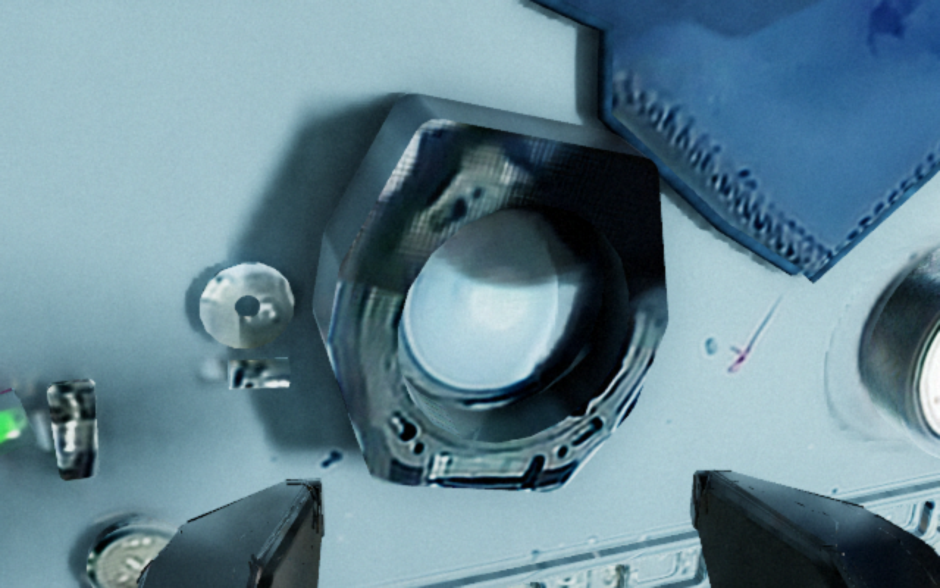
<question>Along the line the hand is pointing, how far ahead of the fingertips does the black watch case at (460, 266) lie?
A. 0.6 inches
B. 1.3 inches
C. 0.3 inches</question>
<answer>B. 1.3 inches</answer>
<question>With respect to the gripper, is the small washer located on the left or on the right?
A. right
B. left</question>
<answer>B. left</answer>
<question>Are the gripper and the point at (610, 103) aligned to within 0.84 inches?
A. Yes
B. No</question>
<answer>B. No</answer>
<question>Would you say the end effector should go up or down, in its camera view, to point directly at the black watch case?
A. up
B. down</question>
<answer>A. up</answer>
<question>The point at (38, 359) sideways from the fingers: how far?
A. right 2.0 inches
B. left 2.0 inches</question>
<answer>B. left 2.0 inches</answer>
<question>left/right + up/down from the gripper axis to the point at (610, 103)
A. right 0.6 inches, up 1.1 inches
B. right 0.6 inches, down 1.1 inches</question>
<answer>A. right 0.6 inches, up 1.1 inches</answer>
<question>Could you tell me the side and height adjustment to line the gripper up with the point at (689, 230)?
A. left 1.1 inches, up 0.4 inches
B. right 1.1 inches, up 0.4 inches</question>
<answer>B. right 1.1 inches, up 0.4 inches</answer>
